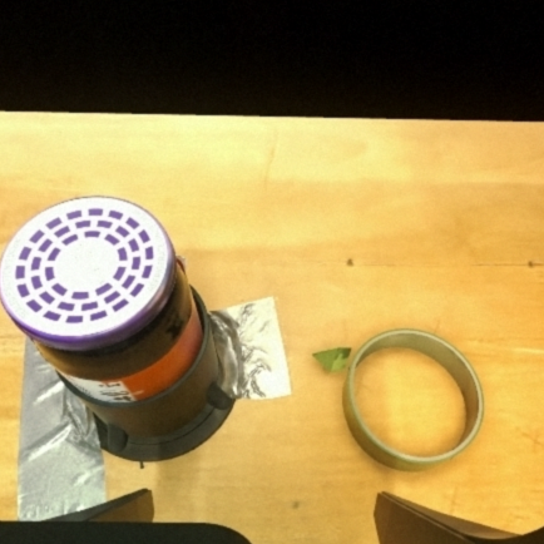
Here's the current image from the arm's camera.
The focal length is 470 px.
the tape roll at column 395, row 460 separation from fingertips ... 13.0 centimetres
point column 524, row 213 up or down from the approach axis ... up
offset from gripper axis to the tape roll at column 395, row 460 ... right 7.1 centimetres / down 7.1 centimetres
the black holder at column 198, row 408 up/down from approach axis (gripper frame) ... down 5.1 centimetres
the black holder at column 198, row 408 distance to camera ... 27.5 centimetres
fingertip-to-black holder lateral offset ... left 4.1 centimetres
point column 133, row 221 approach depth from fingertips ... 7.8 centimetres
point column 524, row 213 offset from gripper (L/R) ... right 20.1 centimetres
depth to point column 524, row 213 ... 37.2 centimetres
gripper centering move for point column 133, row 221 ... left 5.3 centimetres / up 7.1 centimetres
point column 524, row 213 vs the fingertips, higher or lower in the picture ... higher
